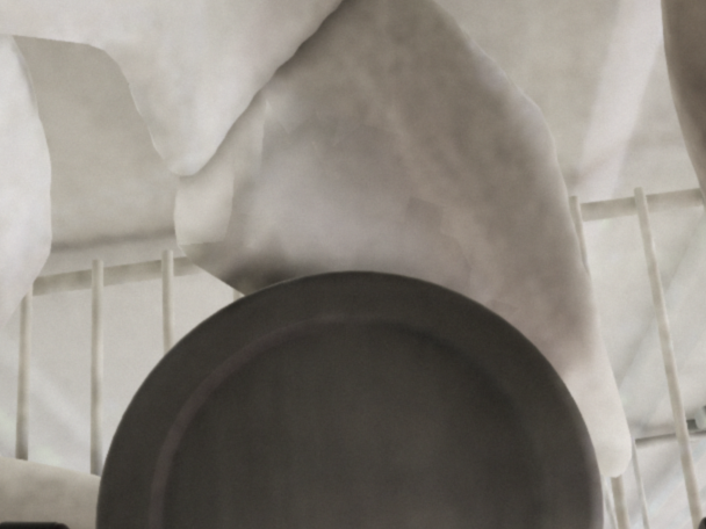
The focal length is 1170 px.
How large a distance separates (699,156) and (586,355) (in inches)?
1.42

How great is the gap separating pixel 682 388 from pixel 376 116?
0.900 ft

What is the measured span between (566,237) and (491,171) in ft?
0.054

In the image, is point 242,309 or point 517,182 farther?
point 517,182

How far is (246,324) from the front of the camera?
108 mm

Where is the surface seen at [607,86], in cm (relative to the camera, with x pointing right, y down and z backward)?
(4.5, -3.1, -20.4)

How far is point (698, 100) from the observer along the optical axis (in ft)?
0.367

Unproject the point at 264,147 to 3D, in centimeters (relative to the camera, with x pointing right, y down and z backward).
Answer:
(-0.9, -1.1, -11.5)

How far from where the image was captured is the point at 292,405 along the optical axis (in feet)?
0.345

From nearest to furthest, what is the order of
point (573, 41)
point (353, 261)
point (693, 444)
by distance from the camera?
point (353, 261) < point (573, 41) < point (693, 444)

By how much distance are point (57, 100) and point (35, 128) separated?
0.269 feet

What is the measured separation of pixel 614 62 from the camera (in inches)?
7.77

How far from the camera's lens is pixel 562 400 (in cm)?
10.3

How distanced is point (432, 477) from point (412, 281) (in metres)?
0.019

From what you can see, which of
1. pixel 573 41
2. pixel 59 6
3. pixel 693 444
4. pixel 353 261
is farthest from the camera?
pixel 693 444

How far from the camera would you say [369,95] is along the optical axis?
0.121m

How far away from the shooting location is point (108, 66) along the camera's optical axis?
0.180m

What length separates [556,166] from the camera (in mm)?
147

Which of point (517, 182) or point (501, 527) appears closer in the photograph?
point (501, 527)

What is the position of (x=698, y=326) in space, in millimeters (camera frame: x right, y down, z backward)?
(97, 17, -322)

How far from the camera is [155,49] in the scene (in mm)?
102

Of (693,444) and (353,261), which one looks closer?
(353,261)

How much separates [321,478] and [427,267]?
3.4 centimetres
